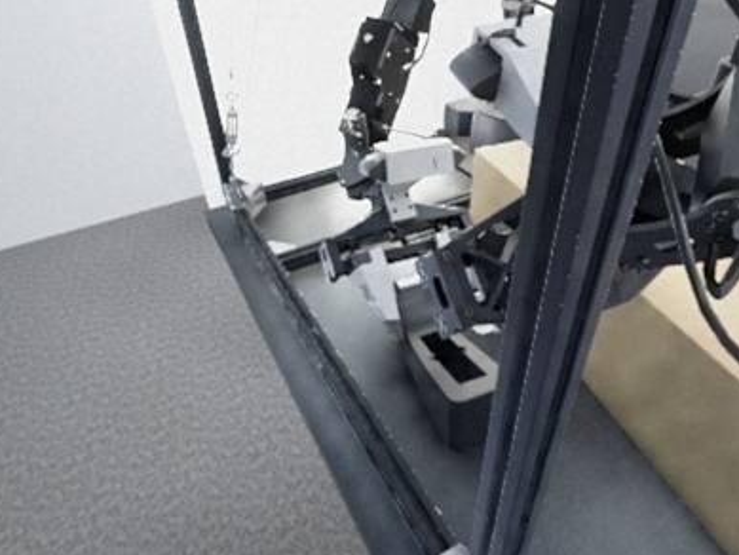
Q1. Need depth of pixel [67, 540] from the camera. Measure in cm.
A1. 112.8 cm.

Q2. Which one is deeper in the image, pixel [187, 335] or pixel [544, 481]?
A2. Pixel [187, 335].

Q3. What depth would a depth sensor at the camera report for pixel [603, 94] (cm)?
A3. 9.8 cm.

